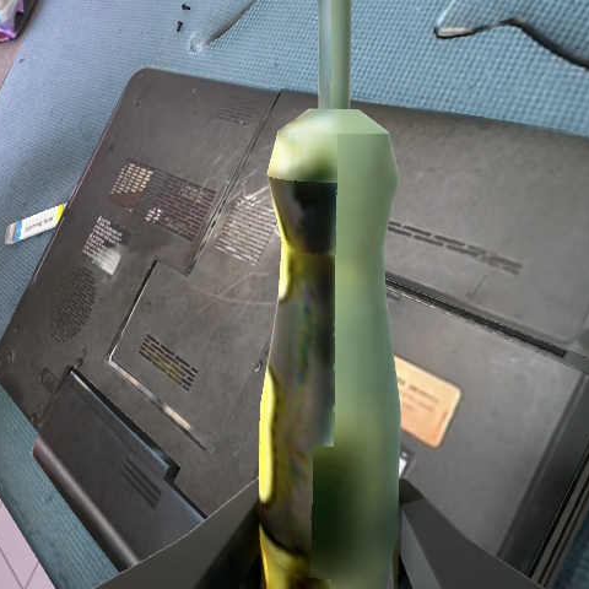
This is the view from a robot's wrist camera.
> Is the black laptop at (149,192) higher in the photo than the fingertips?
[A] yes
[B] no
A
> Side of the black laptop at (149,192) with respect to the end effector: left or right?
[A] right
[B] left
B
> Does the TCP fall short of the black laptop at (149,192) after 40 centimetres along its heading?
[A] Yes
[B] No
B
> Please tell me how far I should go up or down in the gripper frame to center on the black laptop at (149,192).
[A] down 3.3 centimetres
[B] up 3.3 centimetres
B
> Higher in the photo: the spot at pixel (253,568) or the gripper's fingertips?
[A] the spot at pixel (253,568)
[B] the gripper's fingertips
B
